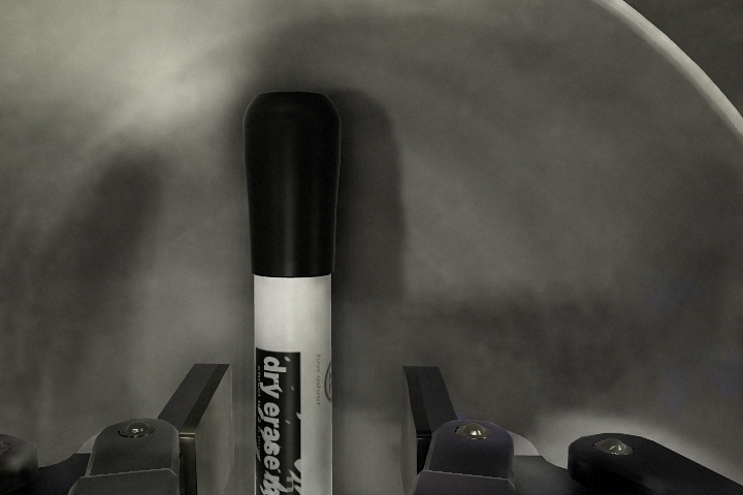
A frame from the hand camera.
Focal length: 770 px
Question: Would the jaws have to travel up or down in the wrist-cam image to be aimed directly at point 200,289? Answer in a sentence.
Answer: Go up to aim at point 200,289.

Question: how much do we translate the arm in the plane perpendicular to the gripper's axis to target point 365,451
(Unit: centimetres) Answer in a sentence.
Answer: Shift 1.1 centimetres right and 1.5 centimetres down.

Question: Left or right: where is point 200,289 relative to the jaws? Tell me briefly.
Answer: Left!

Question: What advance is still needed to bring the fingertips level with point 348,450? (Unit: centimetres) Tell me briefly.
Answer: Looks like 1.4 centimetres.

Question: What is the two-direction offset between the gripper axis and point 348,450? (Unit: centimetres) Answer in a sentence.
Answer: It needs 0.7 centimetres right and 1.4 centimetres down.

